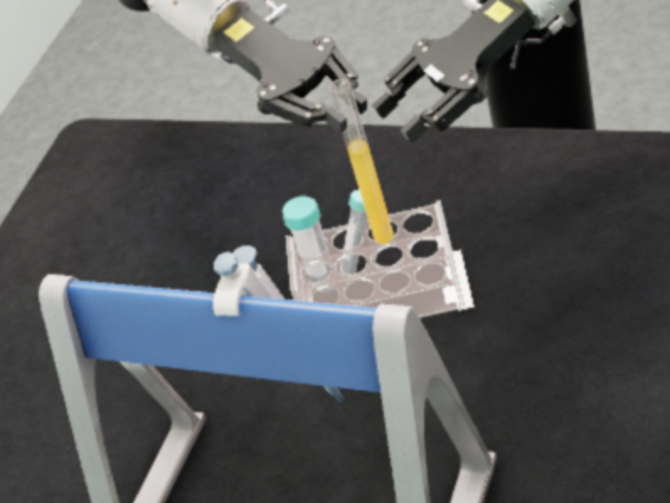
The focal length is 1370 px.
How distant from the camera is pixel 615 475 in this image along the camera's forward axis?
1142 millimetres

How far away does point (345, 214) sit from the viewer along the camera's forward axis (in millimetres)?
1445

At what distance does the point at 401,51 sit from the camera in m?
3.000

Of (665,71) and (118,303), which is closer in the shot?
(118,303)

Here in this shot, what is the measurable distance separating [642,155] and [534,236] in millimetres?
149

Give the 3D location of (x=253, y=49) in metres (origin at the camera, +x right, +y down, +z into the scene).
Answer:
(-0.071, -0.176, 1.184)

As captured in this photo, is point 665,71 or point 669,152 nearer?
point 669,152

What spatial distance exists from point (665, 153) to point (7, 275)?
2.343ft

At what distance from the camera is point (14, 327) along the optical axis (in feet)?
4.721

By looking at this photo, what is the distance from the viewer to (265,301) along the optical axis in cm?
99.0

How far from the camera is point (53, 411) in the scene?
4.389ft

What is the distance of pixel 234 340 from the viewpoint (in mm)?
1014

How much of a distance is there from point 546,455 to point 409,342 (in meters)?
0.273

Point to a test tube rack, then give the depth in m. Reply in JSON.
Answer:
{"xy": [391, 283], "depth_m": 1.348}

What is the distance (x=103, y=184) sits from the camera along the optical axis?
1.580 m

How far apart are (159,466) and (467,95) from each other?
43.3cm

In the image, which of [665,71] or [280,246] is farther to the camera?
[665,71]

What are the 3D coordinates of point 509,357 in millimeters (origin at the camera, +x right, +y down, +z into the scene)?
(157, 96, 1255)
